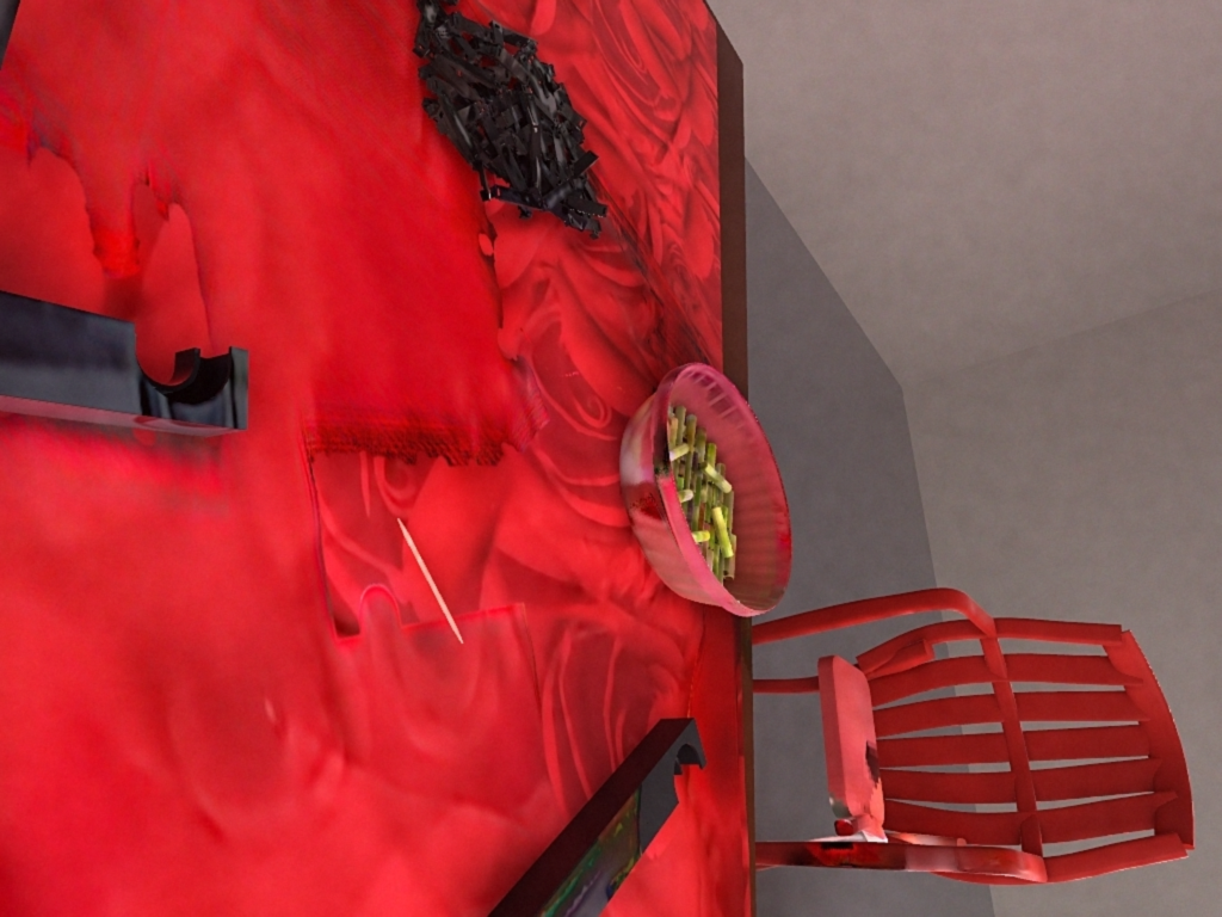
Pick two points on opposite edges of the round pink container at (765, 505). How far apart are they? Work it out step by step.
Actual size ≈ 15.9 cm
Opposite edges: (664, 377), (743, 615)
Apparent size = sqrt((743 - 664)^2 + (615 - 377)^2) = 251 px
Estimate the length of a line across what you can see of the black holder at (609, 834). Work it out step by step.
Actual size ≈ 3.7 cm
Opposite edges: (581, 809), (638, 859)
Apparent size = sqrt((638 - 581)^2 + (859 - 809)^2) = 76 px
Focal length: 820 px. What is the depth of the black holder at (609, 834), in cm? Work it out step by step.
Depth = focal length * actual size / apparent size = 820 * 3.7 / 76 = 39.9 cm
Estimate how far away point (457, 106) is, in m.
0.482
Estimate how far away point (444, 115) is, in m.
0.460
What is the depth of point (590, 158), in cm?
57.5
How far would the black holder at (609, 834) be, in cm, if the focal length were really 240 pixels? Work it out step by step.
Depth = focal length * actual size / apparent size = 240 * 3.7 / 76 = 11.7 cm
